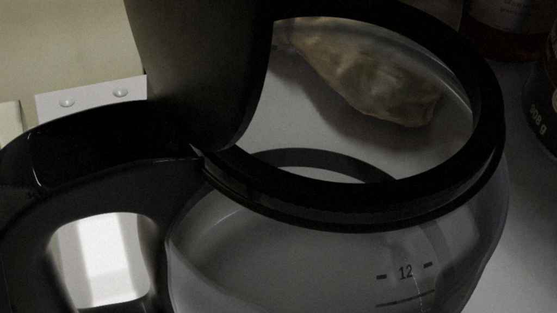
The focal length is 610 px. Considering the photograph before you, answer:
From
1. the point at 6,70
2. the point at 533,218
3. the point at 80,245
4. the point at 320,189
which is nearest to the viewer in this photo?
the point at 320,189

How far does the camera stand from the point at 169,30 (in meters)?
0.15

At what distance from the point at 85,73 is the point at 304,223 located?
1660 mm

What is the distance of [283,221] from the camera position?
181 millimetres

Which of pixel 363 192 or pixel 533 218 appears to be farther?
pixel 533 218

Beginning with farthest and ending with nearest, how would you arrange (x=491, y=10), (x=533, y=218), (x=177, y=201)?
1. (x=491, y=10)
2. (x=533, y=218)
3. (x=177, y=201)

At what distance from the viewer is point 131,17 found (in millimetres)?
189

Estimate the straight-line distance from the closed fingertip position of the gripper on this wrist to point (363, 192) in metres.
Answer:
0.08

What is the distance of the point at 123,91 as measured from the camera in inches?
16.92

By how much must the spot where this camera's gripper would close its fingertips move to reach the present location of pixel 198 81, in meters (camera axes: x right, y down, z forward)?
(-0.023, -0.029, 0.044)

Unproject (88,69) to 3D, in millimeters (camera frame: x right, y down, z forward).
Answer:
(-543, -248, 1735)

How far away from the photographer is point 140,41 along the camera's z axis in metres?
0.19

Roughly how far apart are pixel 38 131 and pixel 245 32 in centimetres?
10.7

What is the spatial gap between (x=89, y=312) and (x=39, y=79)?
1571 mm

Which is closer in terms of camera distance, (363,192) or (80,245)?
(363,192)

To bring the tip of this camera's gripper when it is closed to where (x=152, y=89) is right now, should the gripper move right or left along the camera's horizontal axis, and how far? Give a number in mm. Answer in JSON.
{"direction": "left", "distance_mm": 43}

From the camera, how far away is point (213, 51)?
12.7 centimetres

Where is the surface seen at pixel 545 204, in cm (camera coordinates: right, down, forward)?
(17.0, 3.0, 38.5)

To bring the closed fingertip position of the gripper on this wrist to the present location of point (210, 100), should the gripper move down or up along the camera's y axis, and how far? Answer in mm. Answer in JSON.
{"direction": "up", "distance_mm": 24}

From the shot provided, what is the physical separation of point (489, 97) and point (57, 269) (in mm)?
164

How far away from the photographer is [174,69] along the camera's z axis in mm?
156

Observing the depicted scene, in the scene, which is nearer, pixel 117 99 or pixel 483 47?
pixel 117 99

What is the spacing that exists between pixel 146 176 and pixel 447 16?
0.31m

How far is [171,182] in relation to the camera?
7.57 inches

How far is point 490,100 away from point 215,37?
12.2cm

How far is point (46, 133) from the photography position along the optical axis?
19.2 centimetres

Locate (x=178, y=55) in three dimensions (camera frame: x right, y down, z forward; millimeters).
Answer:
(-25, -25, 150)
